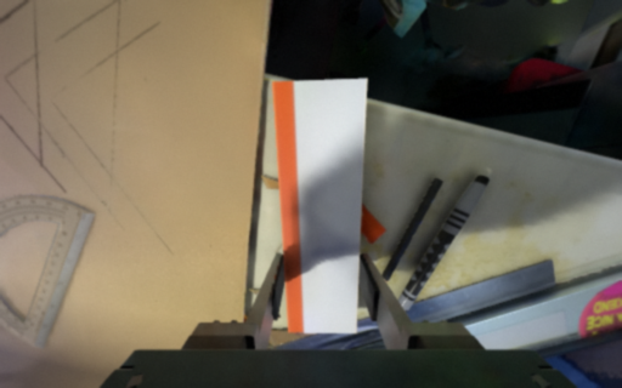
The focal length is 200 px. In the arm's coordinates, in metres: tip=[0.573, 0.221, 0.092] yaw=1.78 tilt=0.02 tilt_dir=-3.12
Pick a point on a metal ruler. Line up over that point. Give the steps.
Metal ruler: pixel (461, 304)
Going straight down, the gripper lands at: (320, 255)
Error right in the picture ≈ 0.132 m
Error up in the picture ≈ -0.049 m
Picture right, in the arm's axes = (cos(yaw), sin(yaw)) = (cos(1.78), sin(1.78)) = (-0.208, 0.978)
Picture up, in the arm's axes = (-sin(yaw), cos(yaw)) = (-0.978, -0.208)
Move = error right * picture right + error up * picture up = 0.132 * (-0.208, 0.978) + (-0.049) * (-0.978, -0.208) = (0.020, 0.139) m
Goal = tip + move = (0.573, 0.221) + (0.020, 0.139) = (0.593, 0.360) m
Length of the move = sqrt(0.020^2 + 0.139^2) = 0.140 m
Lined up before the move (within 0.02 m)? 0.140 >= 0.02, so no
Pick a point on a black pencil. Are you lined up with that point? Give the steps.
Black pencil: pixel (423, 210)
Going straight down, the gripper lands at: (320, 255)
Error right in the picture ≈ 0.082 m
Error up in the picture ≈ 0.045 m
Picture right, in the arm's axes = (cos(yaw), sin(yaw)) = (cos(1.78), sin(1.78)) = (-0.208, 0.978)
Picture up, in the arm's axes = (-sin(yaw), cos(yaw)) = (-0.978, -0.208)
Move = error right * picture right + error up * picture up = 0.082 * (-0.208, 0.978) + 0.045 * (-0.978, -0.208) = (-0.061, 0.071) m
Goal = tip + move = (0.573, 0.221) + (-0.061, 0.071) = (0.512, 0.292) m
Length of the move = sqrt((-0.061)^2 + 0.071^2) = 0.094 m
Lined up (within 0.02 m)? 0.094 >= 0.02, so no
